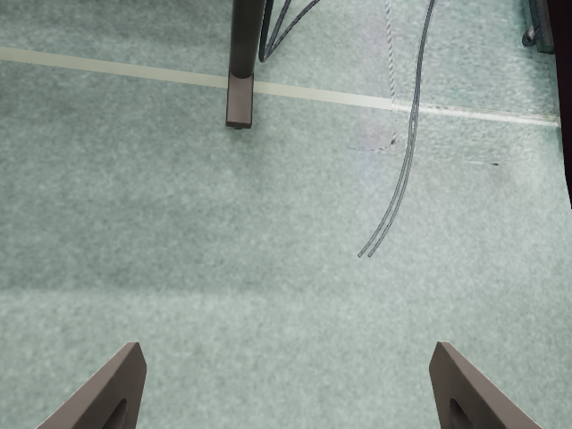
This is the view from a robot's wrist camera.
<question>Estimate the camera's range to the spot at pixel column 163, row 290. In m, please. Round it. Just the number.</question>
<answer>0.77</answer>
<question>how far away is the spot at pixel column 526, row 198 from the camera in this shot
In m, please. Round it. Just the number.</question>
<answer>0.99</answer>
<question>What depth would a depth sensor at the camera report for the spot at pixel column 45, row 71? In m, please. Round it. Just the number.</question>
<answer>0.83</answer>
